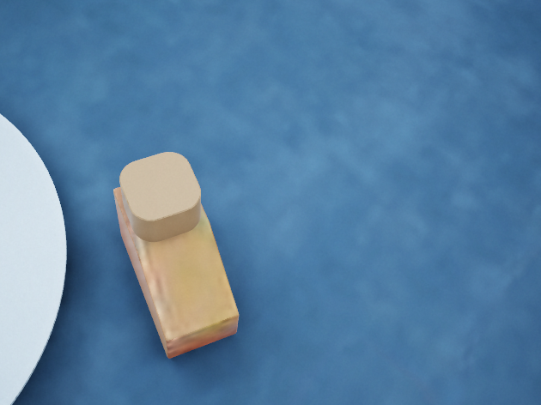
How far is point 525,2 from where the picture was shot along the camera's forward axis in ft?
1.424

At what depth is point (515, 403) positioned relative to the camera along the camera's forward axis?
31.4 centimetres

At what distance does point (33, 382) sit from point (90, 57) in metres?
0.169

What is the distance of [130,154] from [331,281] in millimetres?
113

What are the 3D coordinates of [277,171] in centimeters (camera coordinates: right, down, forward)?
(0.3, -1.5, 36.2)

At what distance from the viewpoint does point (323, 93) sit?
38.8cm

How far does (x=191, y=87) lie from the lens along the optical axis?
38.3cm

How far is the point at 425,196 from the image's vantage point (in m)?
0.362

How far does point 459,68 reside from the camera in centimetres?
40.4

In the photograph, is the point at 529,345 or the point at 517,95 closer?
the point at 529,345

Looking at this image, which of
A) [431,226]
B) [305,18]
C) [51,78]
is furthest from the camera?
[305,18]

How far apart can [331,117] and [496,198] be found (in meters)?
0.090

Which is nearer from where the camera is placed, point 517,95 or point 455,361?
point 455,361

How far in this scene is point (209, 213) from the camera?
0.348m

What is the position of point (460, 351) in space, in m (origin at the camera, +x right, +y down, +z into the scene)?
(0.081, 0.064, 0.324)

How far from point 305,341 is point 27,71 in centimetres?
19.4

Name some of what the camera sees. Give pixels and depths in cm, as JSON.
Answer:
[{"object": "orange block", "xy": [162, 251], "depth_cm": 29.4}]

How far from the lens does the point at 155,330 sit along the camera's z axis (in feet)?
1.041
